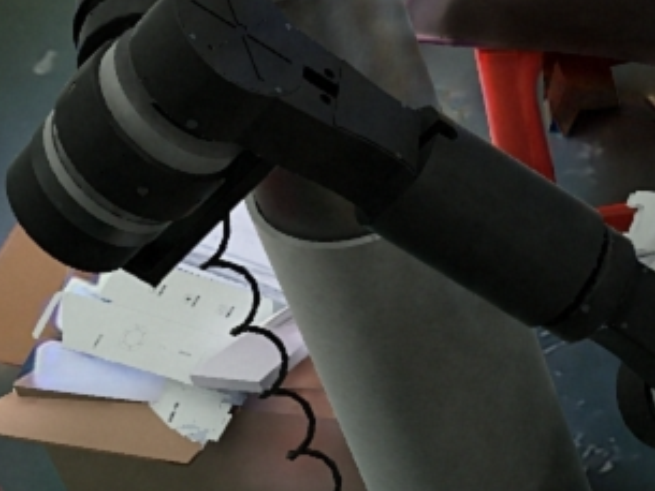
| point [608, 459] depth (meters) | 3.2 |
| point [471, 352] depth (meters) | 2.4 |
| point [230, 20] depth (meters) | 1.7 |
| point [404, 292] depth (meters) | 2.3 |
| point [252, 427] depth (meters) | 3.1 |
